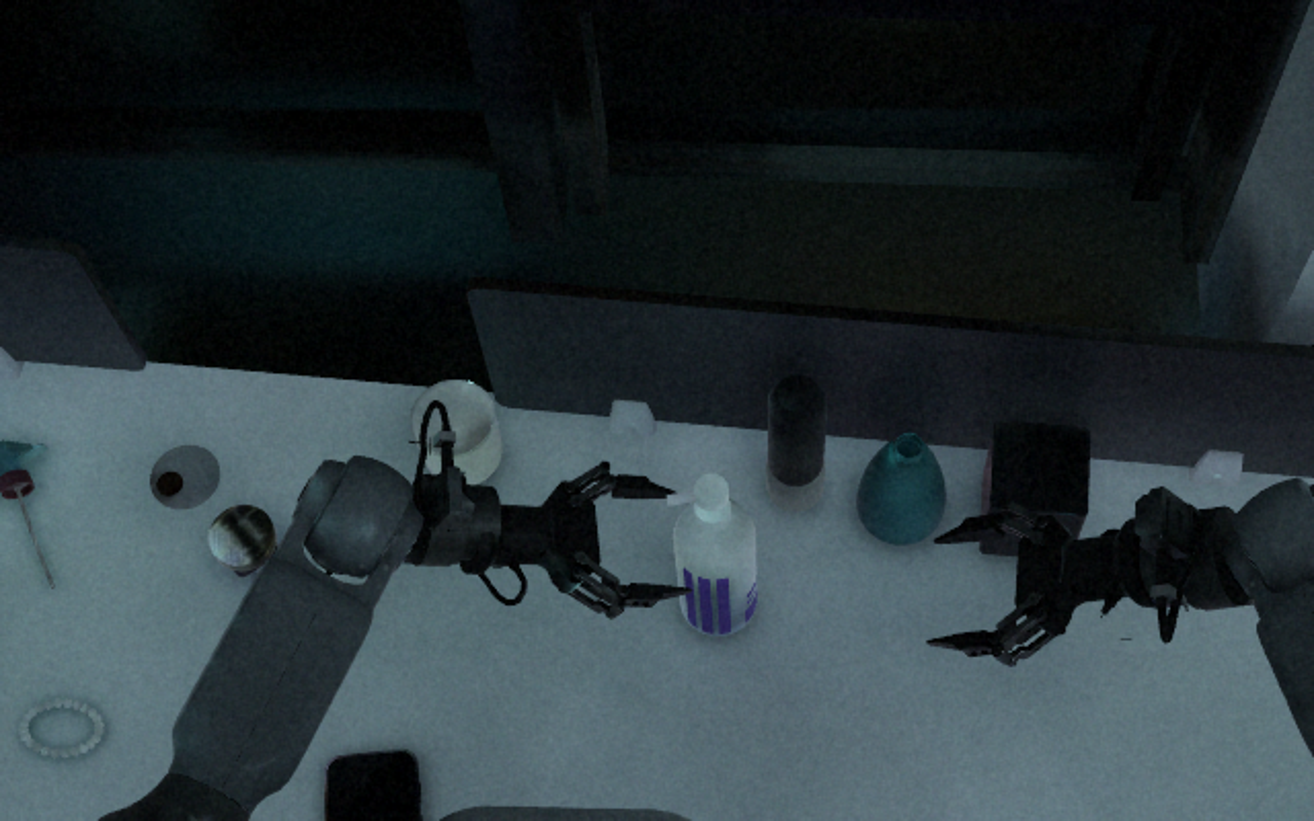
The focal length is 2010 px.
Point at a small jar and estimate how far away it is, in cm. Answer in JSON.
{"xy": [230, 534], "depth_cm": 187.5}
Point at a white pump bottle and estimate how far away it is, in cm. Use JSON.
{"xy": [713, 544], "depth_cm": 167.7}
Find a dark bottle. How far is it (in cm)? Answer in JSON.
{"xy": [797, 475], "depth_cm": 182.3}
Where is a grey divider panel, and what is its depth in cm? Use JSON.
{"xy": [58, 276], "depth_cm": 181.3}
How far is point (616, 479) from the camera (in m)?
1.72
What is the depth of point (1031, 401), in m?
1.80
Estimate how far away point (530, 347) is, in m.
1.82
